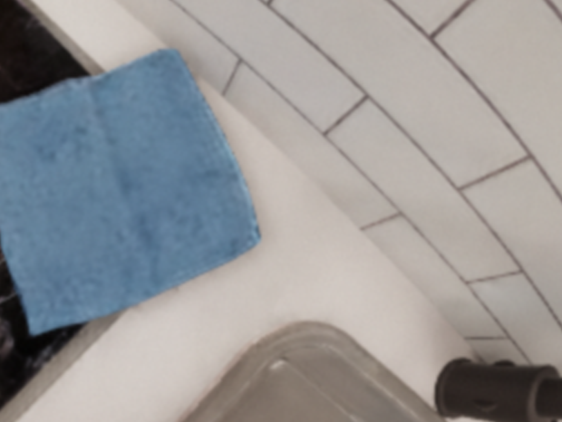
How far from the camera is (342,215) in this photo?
0.709 feet

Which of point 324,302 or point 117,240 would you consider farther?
point 324,302

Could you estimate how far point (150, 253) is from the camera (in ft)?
0.548

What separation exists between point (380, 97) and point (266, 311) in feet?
0.353

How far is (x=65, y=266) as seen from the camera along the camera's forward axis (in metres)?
0.150

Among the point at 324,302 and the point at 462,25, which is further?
the point at 324,302

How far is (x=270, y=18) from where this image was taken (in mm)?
146

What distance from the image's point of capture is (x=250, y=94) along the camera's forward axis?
0.191 m

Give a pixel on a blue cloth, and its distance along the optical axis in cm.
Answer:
(74, 170), 16.2 cm

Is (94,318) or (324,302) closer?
(94,318)

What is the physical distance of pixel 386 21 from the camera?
4.60 inches

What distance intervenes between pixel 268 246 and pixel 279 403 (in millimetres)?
115

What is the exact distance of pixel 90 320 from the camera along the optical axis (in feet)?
0.499

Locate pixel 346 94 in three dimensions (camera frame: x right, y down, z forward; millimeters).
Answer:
(26, -44, 153)

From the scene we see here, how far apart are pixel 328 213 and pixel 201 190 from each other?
0.068m

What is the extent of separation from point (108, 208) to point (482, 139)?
0.147 m

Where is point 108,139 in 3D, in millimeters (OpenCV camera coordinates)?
(-77, -31, 171)

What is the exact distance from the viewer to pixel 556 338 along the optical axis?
0.169 metres
